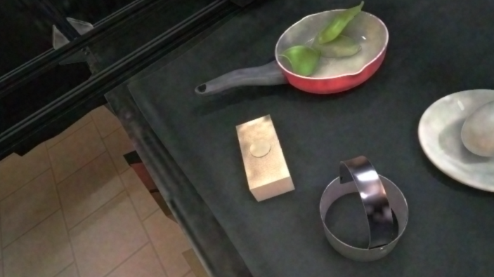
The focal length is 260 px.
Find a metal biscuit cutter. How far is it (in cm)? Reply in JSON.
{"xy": [368, 186], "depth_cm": 13.5}
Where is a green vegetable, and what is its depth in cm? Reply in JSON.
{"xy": [302, 67], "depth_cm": 27.7}
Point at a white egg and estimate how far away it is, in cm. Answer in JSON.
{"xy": [480, 130], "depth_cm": 18.1}
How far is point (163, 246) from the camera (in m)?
1.075
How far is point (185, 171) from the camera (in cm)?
26.1
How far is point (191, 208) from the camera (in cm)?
23.9
